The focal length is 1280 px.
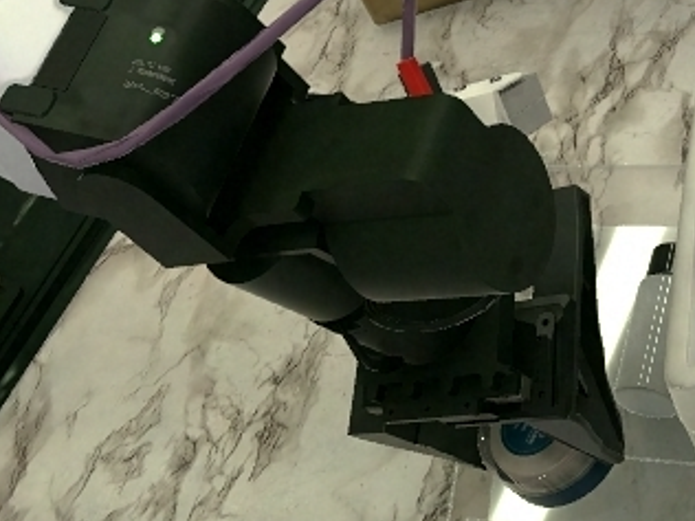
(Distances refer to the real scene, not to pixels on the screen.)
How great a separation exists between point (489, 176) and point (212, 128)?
9.3 cm

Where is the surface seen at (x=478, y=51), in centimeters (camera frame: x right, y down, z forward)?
(9.2, -14.7, 89.4)

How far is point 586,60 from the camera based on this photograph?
2.799 feet

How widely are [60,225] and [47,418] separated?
165mm

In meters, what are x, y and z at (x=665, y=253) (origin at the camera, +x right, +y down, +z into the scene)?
(0.172, -0.004, 0.697)

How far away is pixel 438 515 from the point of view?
0.704m

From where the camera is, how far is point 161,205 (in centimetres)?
42.0

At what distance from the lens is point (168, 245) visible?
0.446 metres

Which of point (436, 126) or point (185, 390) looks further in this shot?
point (185, 390)

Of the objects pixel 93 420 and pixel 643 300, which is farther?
pixel 93 420

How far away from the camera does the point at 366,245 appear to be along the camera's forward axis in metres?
0.431

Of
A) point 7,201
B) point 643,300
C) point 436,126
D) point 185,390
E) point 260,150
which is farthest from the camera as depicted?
point 7,201

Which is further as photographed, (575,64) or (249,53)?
(575,64)

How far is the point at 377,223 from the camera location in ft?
1.395

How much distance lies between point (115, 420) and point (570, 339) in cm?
39.8

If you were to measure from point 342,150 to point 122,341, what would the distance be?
47.1 cm

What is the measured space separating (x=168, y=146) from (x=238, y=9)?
0.234 ft

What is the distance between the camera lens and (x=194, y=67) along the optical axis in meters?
0.424

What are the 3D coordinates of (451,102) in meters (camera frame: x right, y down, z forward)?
(0.034, -0.051, 0.409)

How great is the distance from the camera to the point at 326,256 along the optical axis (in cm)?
44.6

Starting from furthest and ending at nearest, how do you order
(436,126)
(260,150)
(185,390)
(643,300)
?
(185,390)
(643,300)
(260,150)
(436,126)

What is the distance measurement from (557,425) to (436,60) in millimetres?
440

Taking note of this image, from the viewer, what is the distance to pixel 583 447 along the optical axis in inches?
21.58
